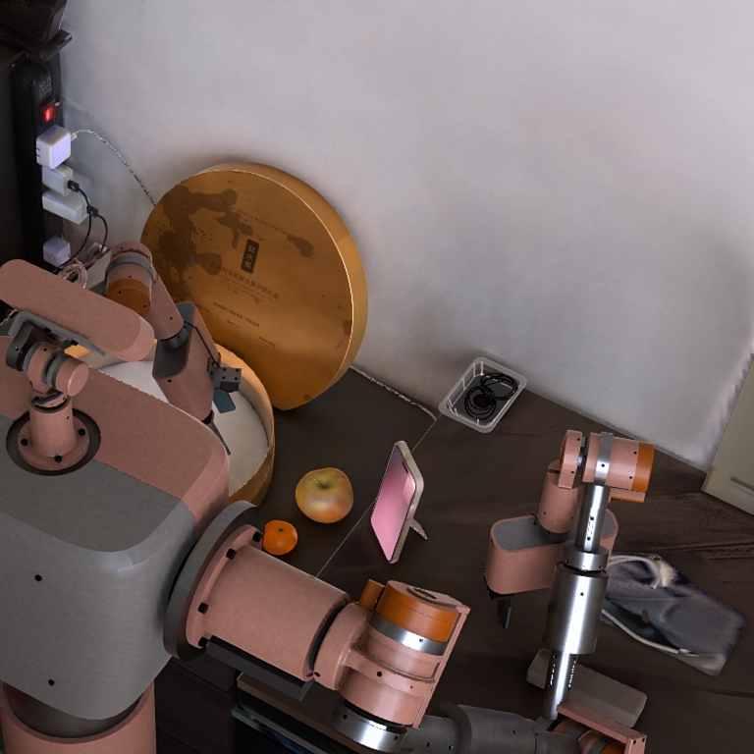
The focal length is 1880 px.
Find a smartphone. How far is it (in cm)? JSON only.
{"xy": [392, 511], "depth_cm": 231.9}
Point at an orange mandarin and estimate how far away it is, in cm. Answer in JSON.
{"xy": [280, 538], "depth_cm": 248.3}
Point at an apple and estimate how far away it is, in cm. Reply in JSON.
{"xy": [323, 492], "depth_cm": 249.8}
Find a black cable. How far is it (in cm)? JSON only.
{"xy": [467, 396], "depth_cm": 254.2}
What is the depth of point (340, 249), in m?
2.531
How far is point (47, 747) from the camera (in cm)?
208.4
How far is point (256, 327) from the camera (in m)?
2.631
